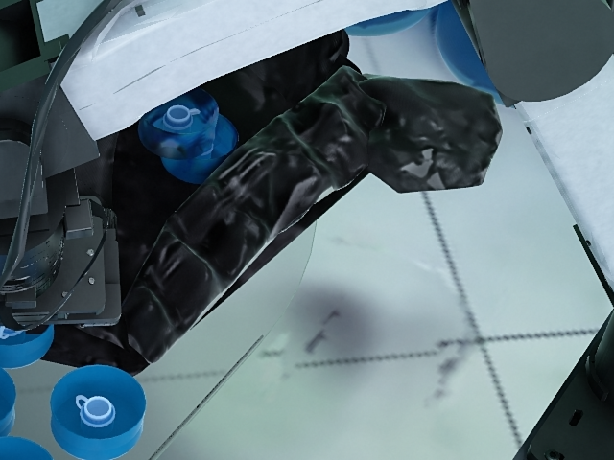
A string stretched from the blue cap seen at 92,420 to the surface at 515,95 would measure 351 millimetres.
The distance from the camera to the blue cap seen at 92,420 is 927 millimetres.
The surface at 269,247 and the surface at 570,154 sit about 318 millimetres from each other.
Between the surface at 515,95 and the surface at 114,329, the more distant from the lens is the surface at 114,329.
Taking depth into account, the surface at 114,329 and the surface at 241,15 are 321 millimetres apart.
From where the picture was taken, the surface at 570,154 is about 798 millimetres away.
The photo places the surface at 469,43 at a depth of 1895 millimetres.
